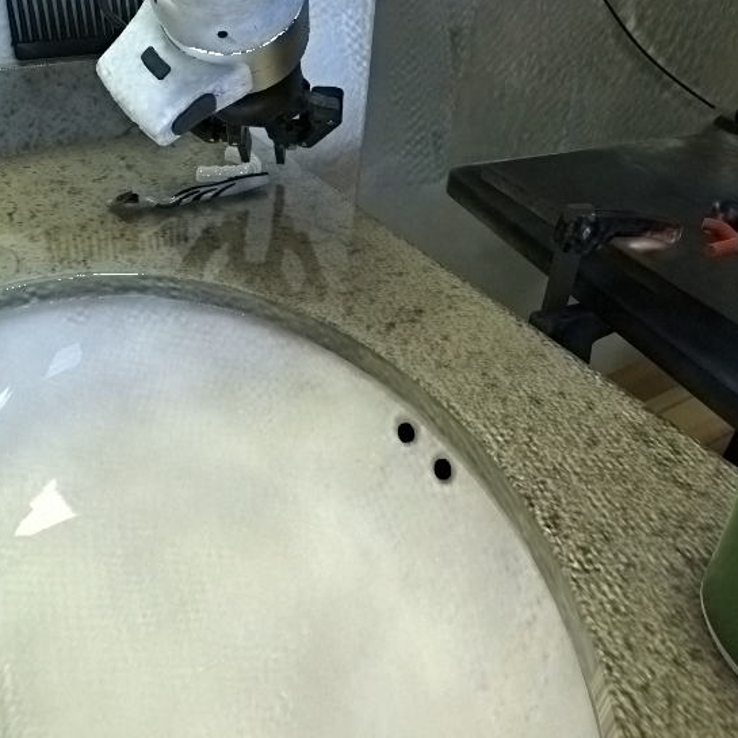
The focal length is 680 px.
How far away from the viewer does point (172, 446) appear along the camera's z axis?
459 millimetres

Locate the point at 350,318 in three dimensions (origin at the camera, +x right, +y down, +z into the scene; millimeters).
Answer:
(-13, -32, 418)

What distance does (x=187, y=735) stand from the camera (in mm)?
358

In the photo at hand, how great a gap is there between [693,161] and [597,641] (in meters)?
0.526

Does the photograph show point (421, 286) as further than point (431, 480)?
Yes

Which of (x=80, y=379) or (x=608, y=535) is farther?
(x=80, y=379)

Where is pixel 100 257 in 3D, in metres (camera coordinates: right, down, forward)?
(-0.184, -0.076, 0.444)

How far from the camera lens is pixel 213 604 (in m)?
0.406

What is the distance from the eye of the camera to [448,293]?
45.3cm

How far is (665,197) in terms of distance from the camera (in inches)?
22.98

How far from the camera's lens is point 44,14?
0.525m

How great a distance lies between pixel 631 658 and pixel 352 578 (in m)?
0.167

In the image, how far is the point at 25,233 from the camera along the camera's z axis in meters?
0.459

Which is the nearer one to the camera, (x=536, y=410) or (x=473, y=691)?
(x=473, y=691)

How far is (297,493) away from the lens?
43.6 centimetres

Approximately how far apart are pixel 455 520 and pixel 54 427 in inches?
10.59

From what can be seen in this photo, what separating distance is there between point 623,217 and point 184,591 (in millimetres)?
373
